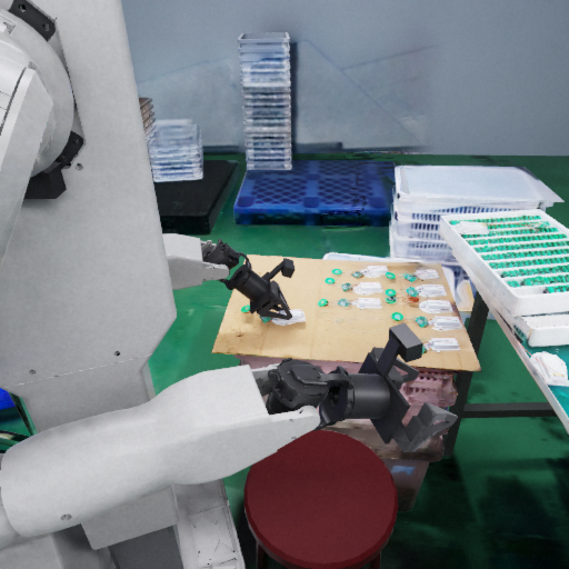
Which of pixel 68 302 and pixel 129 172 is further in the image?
pixel 68 302

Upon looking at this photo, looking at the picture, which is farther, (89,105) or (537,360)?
(537,360)

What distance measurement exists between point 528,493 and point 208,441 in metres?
1.30

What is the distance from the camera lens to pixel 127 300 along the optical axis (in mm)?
599

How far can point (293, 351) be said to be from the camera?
106.9cm

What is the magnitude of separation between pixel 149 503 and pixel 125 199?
56.2cm

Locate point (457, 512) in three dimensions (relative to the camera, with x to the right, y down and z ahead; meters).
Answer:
(0.500, 0.660, 1.371)

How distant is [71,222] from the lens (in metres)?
0.53

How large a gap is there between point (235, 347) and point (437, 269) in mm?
642

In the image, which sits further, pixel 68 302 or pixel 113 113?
pixel 68 302

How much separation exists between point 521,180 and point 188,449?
75.28 inches

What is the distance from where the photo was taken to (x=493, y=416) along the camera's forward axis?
143.1cm

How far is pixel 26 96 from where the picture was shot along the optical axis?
32.1cm

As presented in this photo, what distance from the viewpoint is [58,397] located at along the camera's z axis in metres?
0.64

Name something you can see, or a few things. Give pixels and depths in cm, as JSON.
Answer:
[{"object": "white tray", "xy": [559, 301], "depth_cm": 85.3}]

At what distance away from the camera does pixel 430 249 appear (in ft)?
6.50

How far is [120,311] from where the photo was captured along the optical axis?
60.4 centimetres

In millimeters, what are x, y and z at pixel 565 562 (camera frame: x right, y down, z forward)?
(738, 732, 1248)
